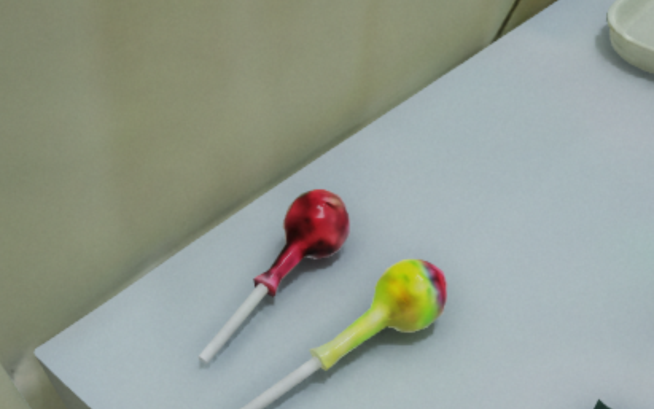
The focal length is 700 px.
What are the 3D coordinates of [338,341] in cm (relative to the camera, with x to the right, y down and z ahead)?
(0.4, 4.6, 23.4)

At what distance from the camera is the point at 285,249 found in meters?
0.269

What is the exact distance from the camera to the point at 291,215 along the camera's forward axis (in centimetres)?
27.1

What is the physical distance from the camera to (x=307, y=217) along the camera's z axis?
10.53 inches

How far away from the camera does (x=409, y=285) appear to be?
236 mm

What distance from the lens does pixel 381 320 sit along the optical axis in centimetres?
23.9

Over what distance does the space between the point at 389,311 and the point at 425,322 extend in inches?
0.54

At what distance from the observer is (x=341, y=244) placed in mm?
275

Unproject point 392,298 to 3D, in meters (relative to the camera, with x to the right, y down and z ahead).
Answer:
(0.022, 0.032, 0.237)

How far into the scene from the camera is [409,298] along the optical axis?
0.235m

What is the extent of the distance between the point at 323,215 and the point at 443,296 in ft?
0.187

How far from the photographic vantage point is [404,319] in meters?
0.237

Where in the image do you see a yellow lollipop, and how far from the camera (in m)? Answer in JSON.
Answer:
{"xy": [397, 304], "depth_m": 0.236}

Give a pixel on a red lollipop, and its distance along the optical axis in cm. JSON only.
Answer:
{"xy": [307, 229], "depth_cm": 26.7}
